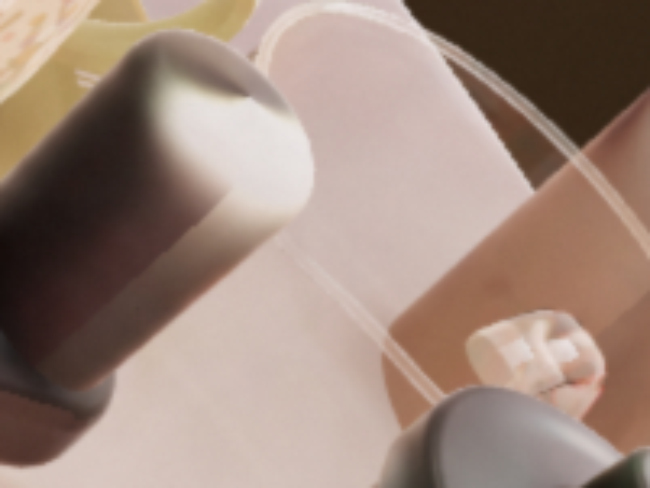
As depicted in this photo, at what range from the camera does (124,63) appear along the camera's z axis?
39.4 cm

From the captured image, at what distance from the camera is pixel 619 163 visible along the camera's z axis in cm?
77.6

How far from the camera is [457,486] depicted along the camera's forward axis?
0.469 metres

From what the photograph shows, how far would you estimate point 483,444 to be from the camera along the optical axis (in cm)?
48.0

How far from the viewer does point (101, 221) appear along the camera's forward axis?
1.286 feet

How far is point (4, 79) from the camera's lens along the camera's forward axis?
0.703 metres

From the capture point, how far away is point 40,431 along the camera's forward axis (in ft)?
1.323
